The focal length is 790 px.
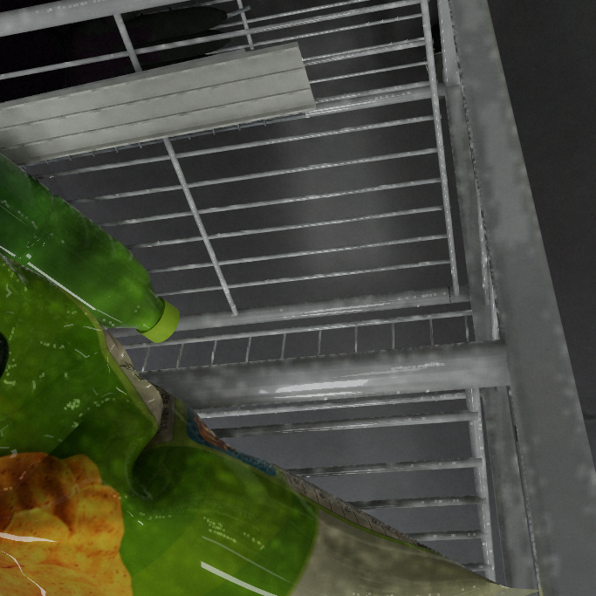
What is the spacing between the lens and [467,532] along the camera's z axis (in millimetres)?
277

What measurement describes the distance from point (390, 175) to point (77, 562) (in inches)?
31.55

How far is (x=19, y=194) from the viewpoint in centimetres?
46.3

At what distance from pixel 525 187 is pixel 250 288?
0.847 meters

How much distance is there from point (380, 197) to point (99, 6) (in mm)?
573

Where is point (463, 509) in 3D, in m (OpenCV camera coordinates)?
(0.304, 0.388, 1.444)

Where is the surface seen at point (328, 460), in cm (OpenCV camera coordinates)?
(5.3, 28.2, 136.2)

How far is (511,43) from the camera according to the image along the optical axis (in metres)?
0.806

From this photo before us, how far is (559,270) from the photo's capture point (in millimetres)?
1018

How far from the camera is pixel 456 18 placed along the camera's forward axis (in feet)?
1.066

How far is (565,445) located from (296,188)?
79.5 cm

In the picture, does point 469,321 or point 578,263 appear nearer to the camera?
point 578,263

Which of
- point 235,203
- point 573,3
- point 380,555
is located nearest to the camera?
point 380,555

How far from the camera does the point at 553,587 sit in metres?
0.158

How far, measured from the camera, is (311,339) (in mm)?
1145

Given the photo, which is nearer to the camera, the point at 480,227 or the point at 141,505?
the point at 141,505

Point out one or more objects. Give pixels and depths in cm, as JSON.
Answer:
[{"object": "price rail", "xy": [206, 89], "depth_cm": 44.5}, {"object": "snack rack", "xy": [515, 311], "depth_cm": 20.9}]

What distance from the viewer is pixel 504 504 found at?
1.443 feet
